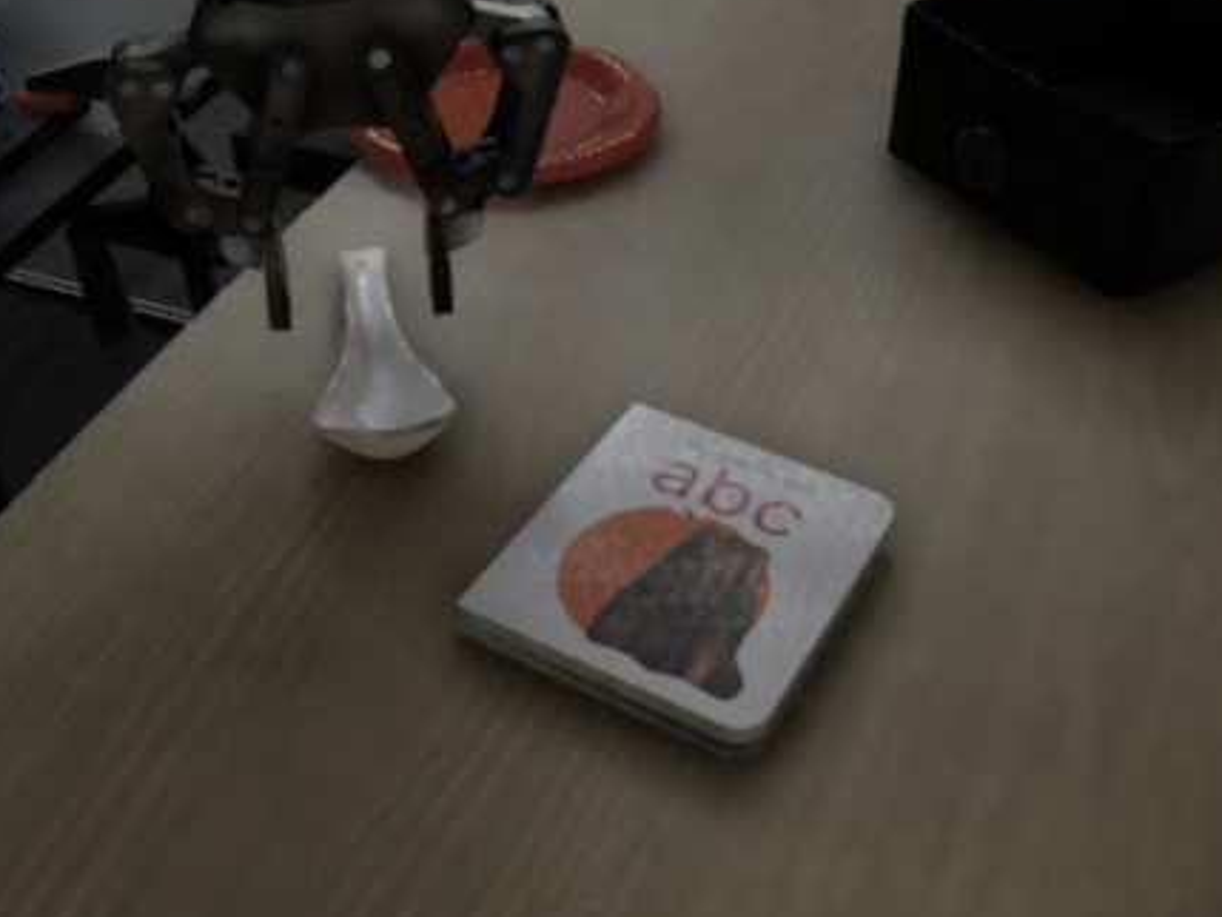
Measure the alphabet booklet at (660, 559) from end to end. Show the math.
Physical size ≈ 9.1 cm
Opposite edges: (544, 506), (831, 639)
Apparent size = √((831 - 544)² + (639 - 506)²) = 316 px
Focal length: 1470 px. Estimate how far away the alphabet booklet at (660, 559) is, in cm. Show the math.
Distance = focal length · physical size / apparent size = 1470 · 9.1 / 316 = 42.3 cm
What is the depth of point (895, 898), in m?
0.332
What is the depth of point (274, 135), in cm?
42.2
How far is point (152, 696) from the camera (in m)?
0.394
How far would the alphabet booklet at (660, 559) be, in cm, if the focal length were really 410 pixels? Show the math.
Distance = focal length · physical size / apparent size = 410 · 9.1 / 316 = 11.8 cm
